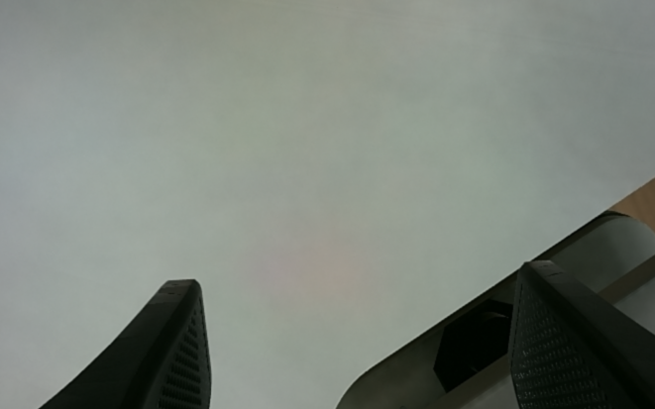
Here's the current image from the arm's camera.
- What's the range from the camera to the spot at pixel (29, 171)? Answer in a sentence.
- The distance from the camera to the spot at pixel (29, 171) comes out to 323 mm.
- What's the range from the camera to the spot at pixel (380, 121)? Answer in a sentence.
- The distance from the camera to the spot at pixel (380, 121) comes out to 360 mm.
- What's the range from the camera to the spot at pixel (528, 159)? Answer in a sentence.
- The distance from the camera to the spot at pixel (528, 159) comes out to 380 mm.
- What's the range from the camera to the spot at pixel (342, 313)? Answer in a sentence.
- The distance from the camera to the spot at pixel (342, 313) comes out to 359 mm.
